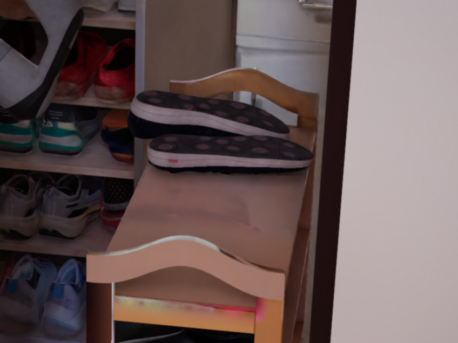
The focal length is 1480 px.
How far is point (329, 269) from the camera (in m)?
1.598
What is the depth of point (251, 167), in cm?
224.9
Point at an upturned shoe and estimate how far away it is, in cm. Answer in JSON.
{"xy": [268, 151], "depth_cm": 225.8}
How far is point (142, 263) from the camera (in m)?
1.854
